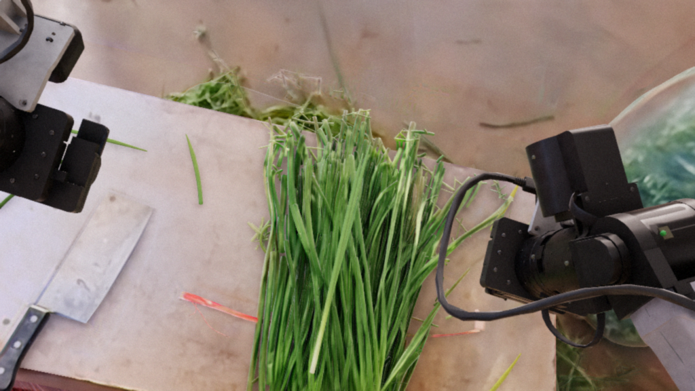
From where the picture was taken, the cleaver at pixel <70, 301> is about 0.837 m away.
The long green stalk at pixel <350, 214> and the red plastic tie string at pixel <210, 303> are 0.201 m apart.
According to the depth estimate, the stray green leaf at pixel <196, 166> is 0.963 m from the camera.
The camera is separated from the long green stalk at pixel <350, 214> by 0.903 m.
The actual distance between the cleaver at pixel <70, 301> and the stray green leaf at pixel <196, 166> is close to 0.236 m.
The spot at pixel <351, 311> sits 0.850 m from the camera.
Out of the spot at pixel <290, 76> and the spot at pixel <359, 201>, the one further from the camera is the spot at pixel <290, 76>.
